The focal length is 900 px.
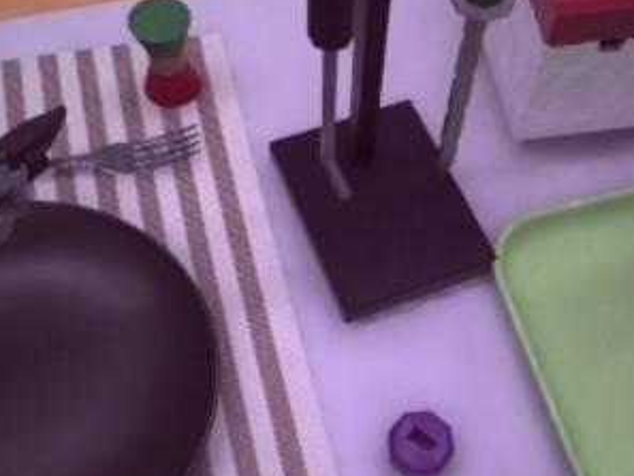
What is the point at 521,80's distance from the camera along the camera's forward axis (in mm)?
516

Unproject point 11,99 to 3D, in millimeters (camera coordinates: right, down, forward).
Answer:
(-186, -85, 562)

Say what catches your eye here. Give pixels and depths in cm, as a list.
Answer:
- fork [109,154]: 53.6 cm

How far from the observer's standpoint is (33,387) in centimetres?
46.2

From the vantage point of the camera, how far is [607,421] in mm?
458

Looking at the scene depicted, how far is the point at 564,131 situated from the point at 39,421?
341 millimetres

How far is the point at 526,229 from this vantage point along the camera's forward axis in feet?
1.670

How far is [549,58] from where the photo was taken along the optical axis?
48.0 cm

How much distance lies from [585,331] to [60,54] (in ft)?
1.193

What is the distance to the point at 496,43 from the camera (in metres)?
0.556

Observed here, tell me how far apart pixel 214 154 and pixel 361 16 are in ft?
0.515

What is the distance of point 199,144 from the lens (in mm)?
546

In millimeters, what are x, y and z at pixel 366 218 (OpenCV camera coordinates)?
(28, -11, 503)

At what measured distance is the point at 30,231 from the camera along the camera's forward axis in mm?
496
